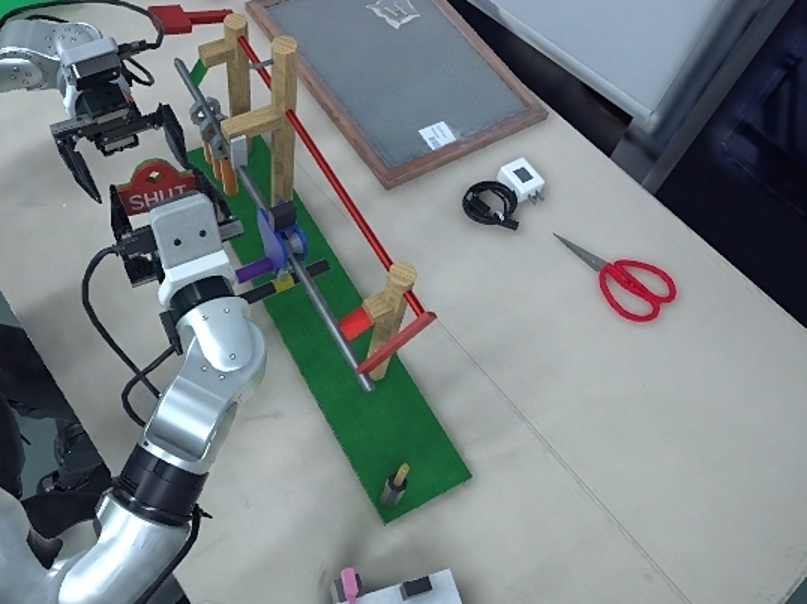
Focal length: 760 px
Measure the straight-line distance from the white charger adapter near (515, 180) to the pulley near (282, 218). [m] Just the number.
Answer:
0.39
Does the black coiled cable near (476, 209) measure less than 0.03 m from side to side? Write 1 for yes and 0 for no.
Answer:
0
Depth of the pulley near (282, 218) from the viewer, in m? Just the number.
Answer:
0.71
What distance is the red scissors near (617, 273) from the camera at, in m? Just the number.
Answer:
0.93
